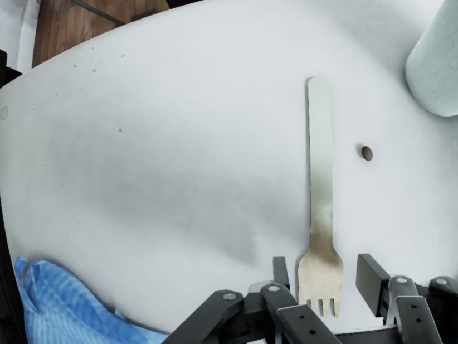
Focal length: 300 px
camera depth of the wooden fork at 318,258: 0.181 meters
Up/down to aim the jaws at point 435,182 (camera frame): up
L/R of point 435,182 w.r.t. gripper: right
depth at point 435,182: 0.185 meters
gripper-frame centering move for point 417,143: right by 0.072 meters, up by 0.076 meters
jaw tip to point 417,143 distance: 0.109 meters
